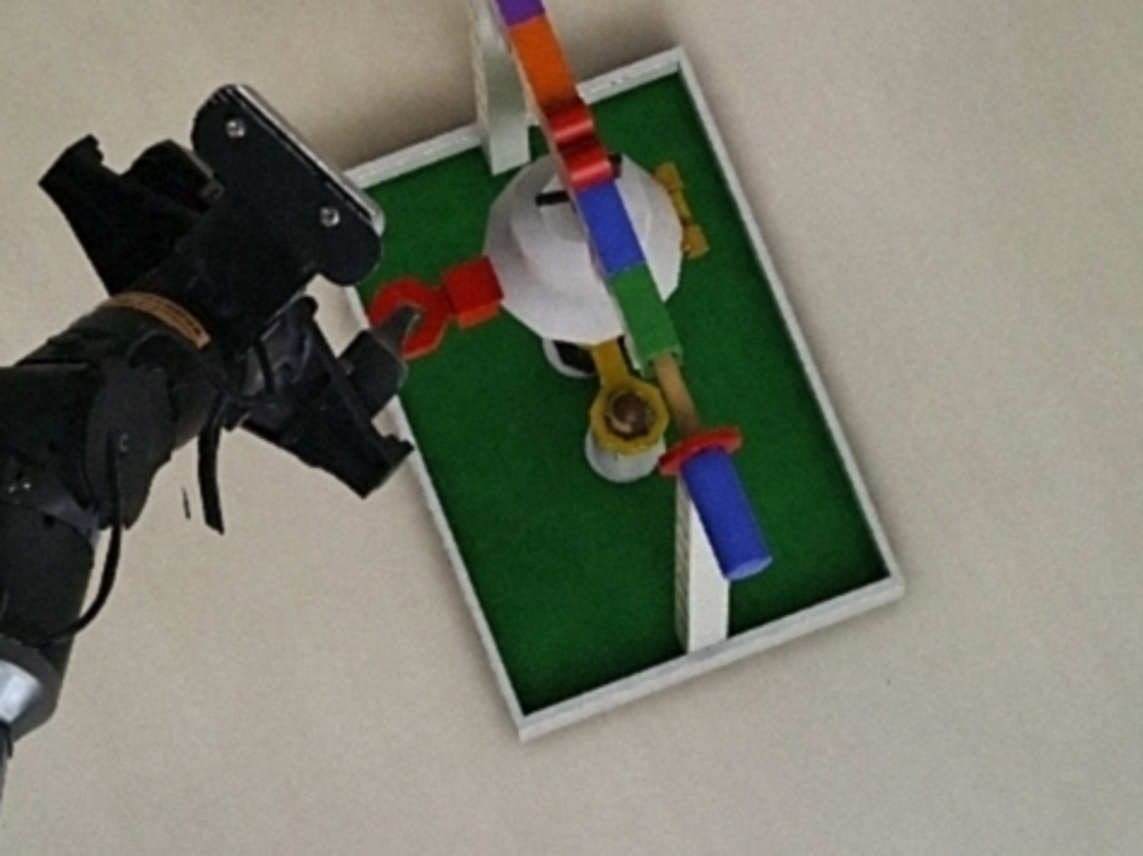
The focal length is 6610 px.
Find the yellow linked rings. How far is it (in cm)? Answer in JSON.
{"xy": [611, 387], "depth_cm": 257.7}
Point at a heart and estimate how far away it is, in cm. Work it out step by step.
Pixel: (572, 138)
Opposite edges: (578, 97), (578, 189)
Apparent size = 189 − 97 = 92 px
Physical size ≈ 3.4 cm
Depth = focal length × physical size ÷ apparent size = 6610 × 3.4 ÷ 92 = 244.3 cm
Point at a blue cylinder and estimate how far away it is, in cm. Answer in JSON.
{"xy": [736, 529], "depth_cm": 231.3}
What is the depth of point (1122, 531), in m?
2.607
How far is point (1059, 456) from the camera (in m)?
2.617
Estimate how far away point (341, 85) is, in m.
2.672
